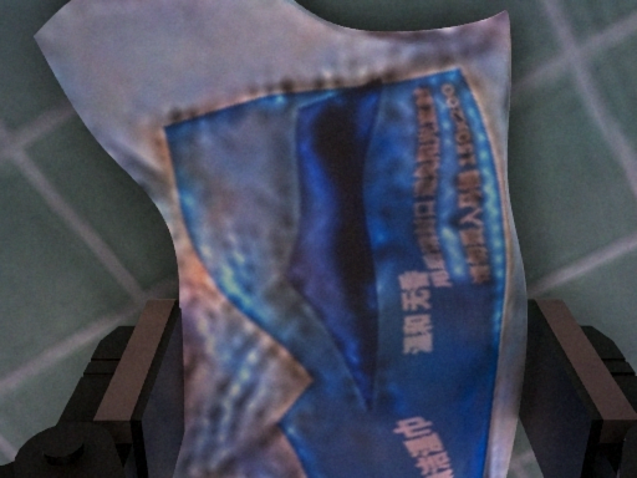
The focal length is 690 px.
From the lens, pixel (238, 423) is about 122 mm away.
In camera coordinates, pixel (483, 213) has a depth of 107 mm.
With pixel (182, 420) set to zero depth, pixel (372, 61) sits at -22 mm.
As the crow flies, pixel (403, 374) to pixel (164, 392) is 38 mm.
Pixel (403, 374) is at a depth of 113 mm.
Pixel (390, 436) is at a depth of 116 mm.
